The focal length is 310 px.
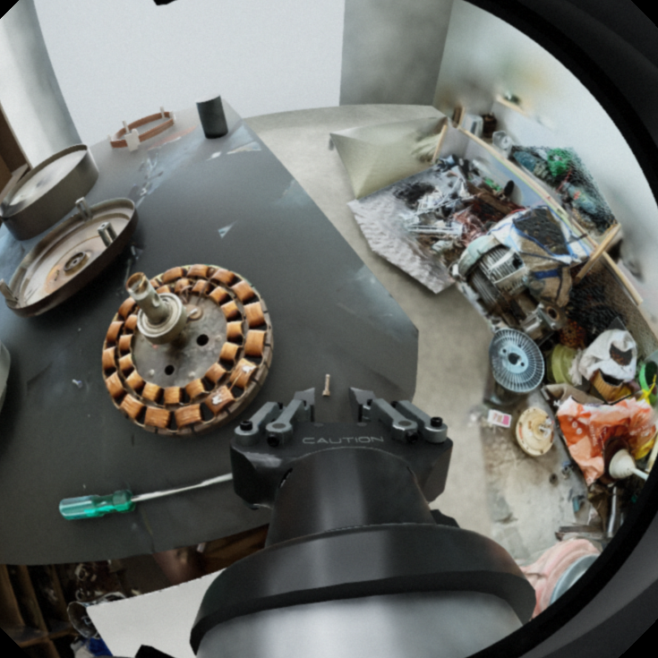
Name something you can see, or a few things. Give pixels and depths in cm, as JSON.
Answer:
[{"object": "blue rotor", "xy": [517, 359], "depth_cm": 90.7}, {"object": "large copper stator", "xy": [209, 362], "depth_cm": 20.6}, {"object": "orange plastic bag", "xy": [581, 419], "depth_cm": 77.6}, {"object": "round metal cover", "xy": [85, 239], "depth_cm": 32.0}]

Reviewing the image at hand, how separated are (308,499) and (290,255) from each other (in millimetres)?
273

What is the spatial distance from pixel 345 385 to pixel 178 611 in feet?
1.370

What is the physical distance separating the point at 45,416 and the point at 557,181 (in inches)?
70.01

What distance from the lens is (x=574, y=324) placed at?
99.6 cm

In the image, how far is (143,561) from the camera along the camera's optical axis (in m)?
0.661

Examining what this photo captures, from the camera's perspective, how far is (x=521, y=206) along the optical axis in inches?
52.63

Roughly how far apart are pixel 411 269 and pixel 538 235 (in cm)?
54.6

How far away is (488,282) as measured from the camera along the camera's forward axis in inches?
46.86

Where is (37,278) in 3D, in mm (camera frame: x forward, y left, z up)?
(274, 390, 65)

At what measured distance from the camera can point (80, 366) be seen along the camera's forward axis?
238 millimetres

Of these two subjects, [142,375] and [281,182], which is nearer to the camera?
[142,375]

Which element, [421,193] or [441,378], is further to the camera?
[421,193]

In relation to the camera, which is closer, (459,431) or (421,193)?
(459,431)

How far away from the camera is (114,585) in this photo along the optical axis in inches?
22.56

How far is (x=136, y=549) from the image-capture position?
0.545 ft

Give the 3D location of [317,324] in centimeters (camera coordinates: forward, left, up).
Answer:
(27.2, 1.0, 0.4)

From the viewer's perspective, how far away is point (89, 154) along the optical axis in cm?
36.8
